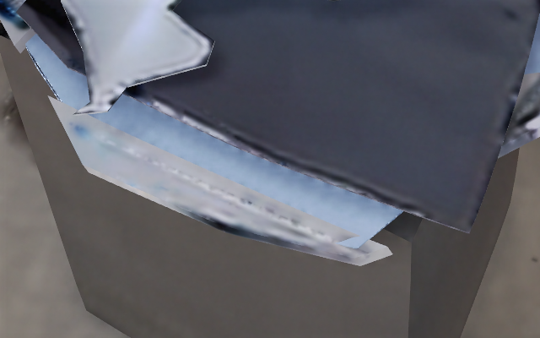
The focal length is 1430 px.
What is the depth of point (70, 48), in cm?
48.2
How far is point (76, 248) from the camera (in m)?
0.646
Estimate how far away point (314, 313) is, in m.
0.550
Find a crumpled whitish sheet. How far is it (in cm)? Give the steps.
Pixel: (111, 52)
Opposite edges: (83, 56), (214, 42)
Span in pixels = √((214 - 83)² + (56 - 42)²) = 132 px
True span ≈ 4.4 cm
Depth = focal length × true span / span in pixels = 1430 × 4.4 / 132 = 47.7 cm
